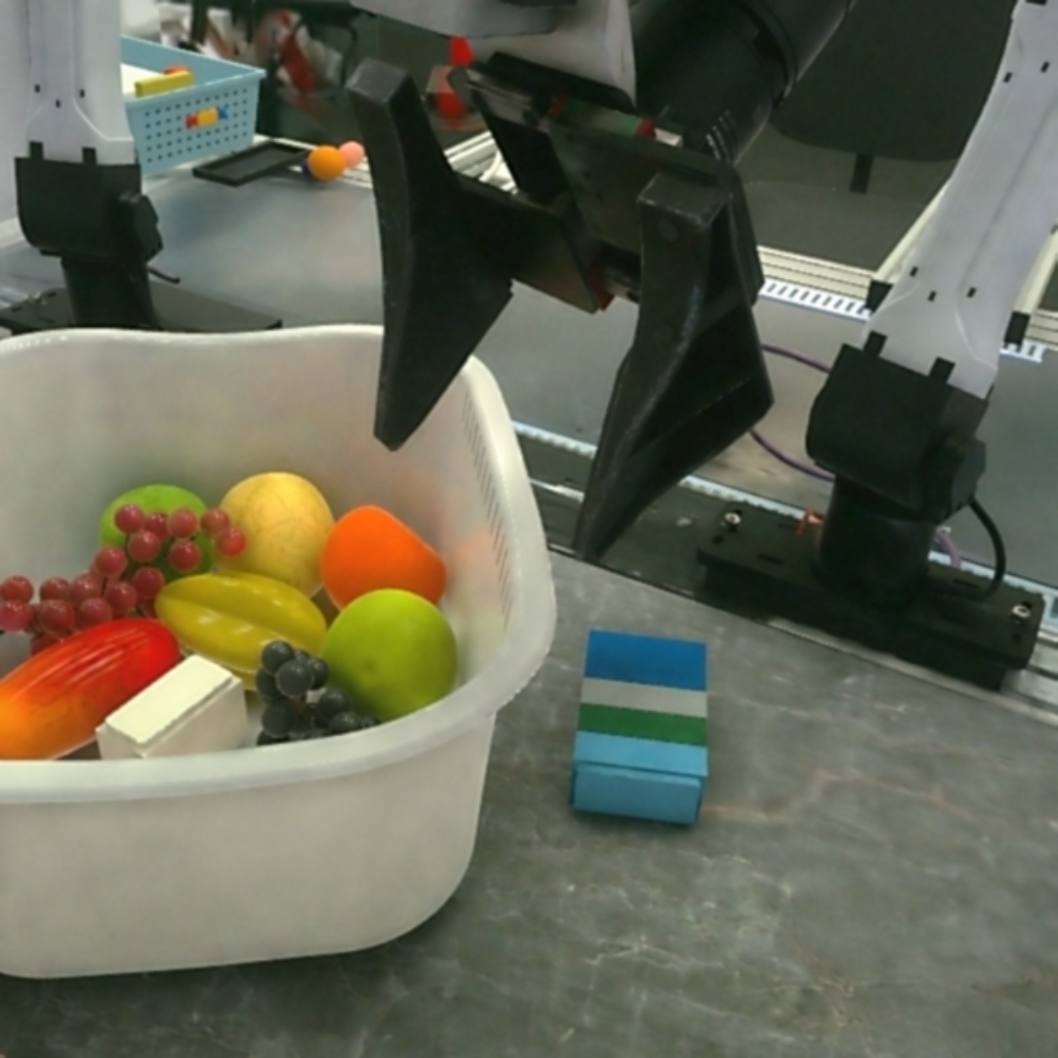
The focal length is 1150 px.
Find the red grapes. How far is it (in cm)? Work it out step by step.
Position in the image: (45, 619)
Opposite edges: (30, 634), (224, 511)
Span in the image = √((224 − 30)² + (634 − 511)²) = 230 px
Actual span ≈ 11.7 cm
Depth = focal length × actual span ÷ span in the image = 1150 × 11.7 ÷ 230 = 58.5 cm
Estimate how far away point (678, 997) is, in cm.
48.0
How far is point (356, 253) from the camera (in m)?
1.140
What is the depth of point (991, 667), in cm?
64.9
